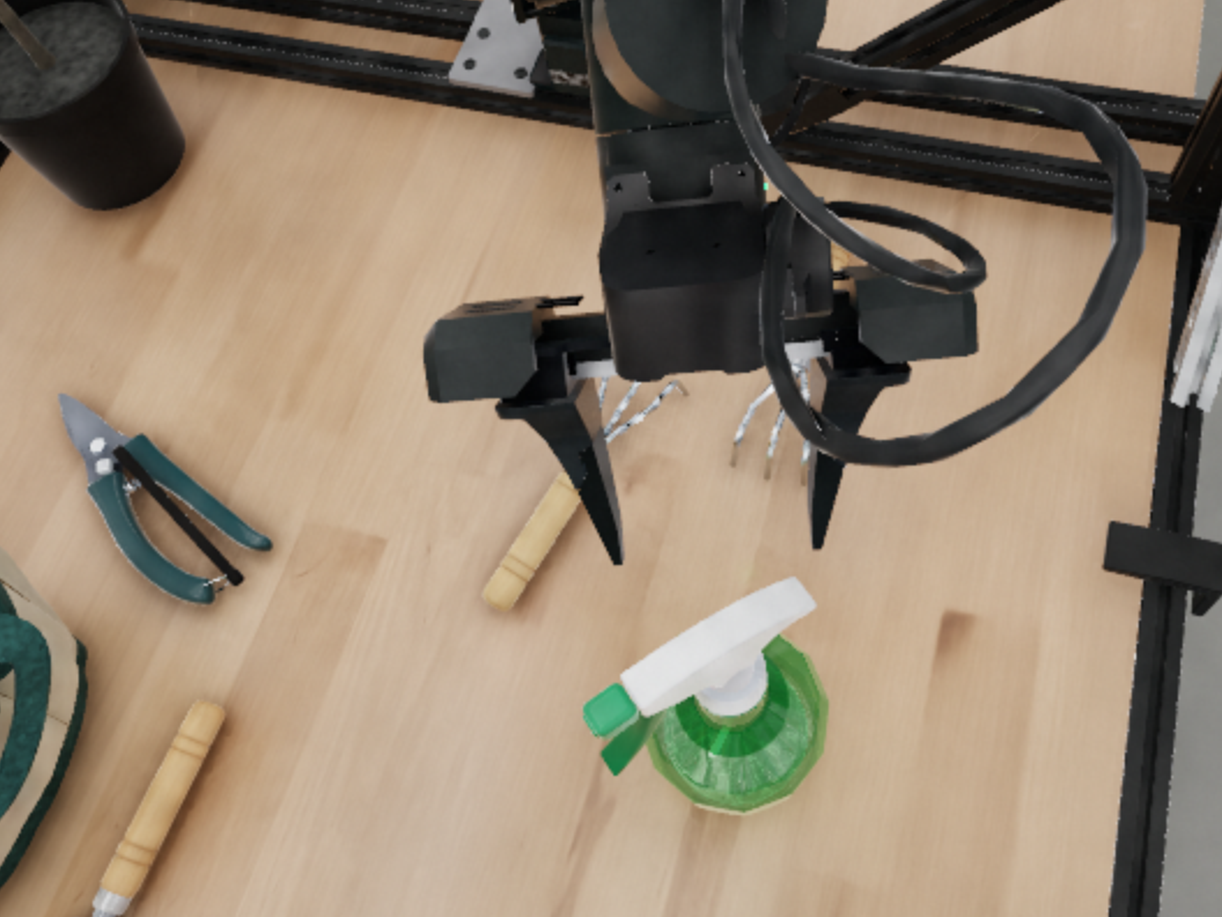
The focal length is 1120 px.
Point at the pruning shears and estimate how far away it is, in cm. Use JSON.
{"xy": [114, 457], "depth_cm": 61.4}
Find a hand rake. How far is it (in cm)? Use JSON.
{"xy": [508, 591], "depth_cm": 55.1}
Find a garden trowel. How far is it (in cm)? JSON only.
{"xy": [146, 832], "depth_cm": 51.5}
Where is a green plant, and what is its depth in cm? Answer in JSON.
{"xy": [114, 144], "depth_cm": 65.9}
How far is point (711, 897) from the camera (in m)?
0.494
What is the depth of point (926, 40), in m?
0.558
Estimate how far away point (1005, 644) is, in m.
0.530
